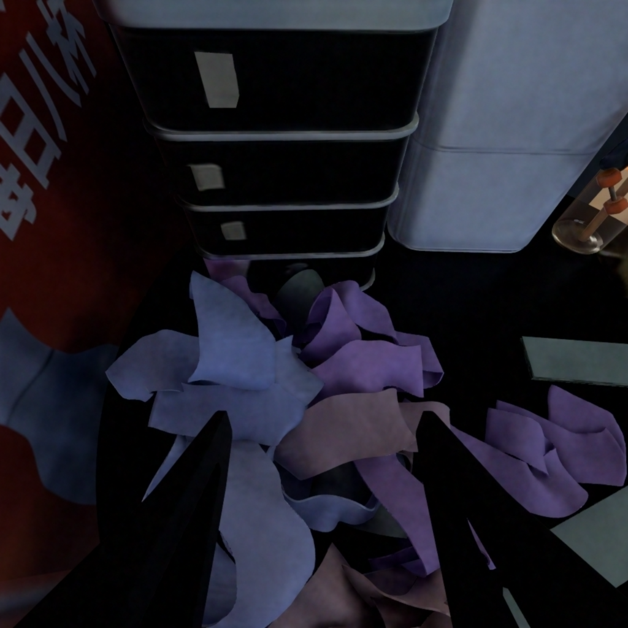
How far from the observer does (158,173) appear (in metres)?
0.475

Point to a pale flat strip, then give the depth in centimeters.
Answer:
(574, 360), 35.3 centimeters

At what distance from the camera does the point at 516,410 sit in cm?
32.3

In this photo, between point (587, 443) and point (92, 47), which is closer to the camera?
point (587, 443)

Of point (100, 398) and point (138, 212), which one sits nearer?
point (100, 398)

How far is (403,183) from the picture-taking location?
39.6 centimetres

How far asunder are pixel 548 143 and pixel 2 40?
1.633ft

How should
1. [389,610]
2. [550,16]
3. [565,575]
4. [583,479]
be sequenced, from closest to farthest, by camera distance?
1. [565,575]
2. [389,610]
3. [550,16]
4. [583,479]

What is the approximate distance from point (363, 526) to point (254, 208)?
11.66 inches

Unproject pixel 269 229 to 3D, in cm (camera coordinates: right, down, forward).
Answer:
(-4.5, -8.6, 31.8)

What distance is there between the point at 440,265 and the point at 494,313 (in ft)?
0.315

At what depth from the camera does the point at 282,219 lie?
308 millimetres

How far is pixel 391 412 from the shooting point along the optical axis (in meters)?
0.245

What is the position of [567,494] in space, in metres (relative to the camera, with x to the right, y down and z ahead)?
(0.218, 0.155, 0.269)

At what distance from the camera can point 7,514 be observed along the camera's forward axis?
0.867 ft

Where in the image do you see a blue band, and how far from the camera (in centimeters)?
(245, 346), 23.2 centimeters

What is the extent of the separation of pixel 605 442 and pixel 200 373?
14.86 inches

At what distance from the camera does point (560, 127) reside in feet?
1.035

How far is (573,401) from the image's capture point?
0.328 meters
